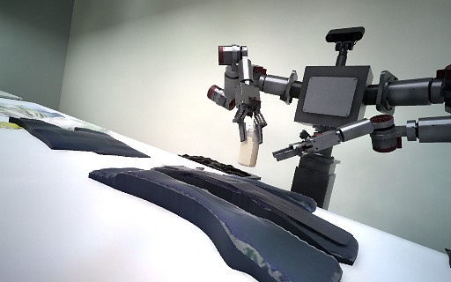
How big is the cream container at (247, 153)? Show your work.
Real size ~ 12.4 cm
Edge pixels: (246, 166), (252, 128)
Size in pixels = sqrt((252 - 246)**2 + (166 - 128)**2) = 38 px
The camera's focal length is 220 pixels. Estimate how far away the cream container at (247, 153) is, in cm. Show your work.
Depth = focal length * real size / size in pixels = 220 * 12.4 / 38 = 71.8 cm
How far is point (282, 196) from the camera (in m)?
0.68
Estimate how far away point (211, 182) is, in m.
0.57
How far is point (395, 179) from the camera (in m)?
1.54
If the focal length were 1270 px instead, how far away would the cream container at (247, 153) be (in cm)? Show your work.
Depth = focal length * real size / size in pixels = 1270 * 12.4 / 38 = 414.4 cm
